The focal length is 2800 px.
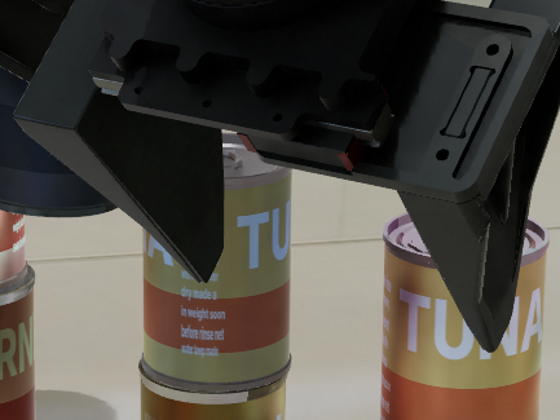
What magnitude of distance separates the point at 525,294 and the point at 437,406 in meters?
0.05

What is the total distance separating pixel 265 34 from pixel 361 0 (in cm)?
2.4

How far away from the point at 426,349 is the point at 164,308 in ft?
0.40

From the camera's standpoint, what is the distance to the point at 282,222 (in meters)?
0.97

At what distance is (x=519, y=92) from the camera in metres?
0.65

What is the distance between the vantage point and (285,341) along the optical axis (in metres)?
0.99

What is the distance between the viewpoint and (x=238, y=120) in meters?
0.66

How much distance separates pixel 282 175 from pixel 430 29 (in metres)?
0.30

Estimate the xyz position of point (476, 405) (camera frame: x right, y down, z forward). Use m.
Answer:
(0.063, 0.062, 0.892)

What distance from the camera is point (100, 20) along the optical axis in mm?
683

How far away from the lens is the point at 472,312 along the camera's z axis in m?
0.69

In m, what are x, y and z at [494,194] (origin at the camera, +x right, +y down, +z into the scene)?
(0.052, -0.004, 0.684)

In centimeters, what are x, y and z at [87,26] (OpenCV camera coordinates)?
(-4.9, -4.7, 71.6)

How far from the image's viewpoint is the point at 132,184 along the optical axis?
72.2 centimetres

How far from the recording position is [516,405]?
0.90 meters

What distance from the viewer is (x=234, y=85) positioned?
66.3cm
